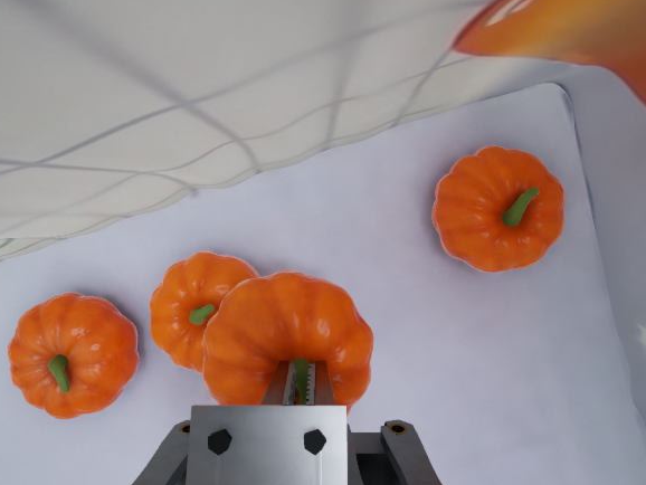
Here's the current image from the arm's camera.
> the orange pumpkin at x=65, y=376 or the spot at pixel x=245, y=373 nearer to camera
Closer: the spot at pixel x=245, y=373
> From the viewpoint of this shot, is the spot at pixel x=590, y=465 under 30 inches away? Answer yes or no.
yes
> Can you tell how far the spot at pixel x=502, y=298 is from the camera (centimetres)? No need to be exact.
Roughly 33 centimetres.
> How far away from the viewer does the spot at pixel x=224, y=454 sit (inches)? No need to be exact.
It's about 3 inches away.
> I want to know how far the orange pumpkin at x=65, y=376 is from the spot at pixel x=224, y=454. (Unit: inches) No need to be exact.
Straight line: 10 inches.
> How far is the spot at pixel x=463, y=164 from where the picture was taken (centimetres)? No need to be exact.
Roughly 29 centimetres.
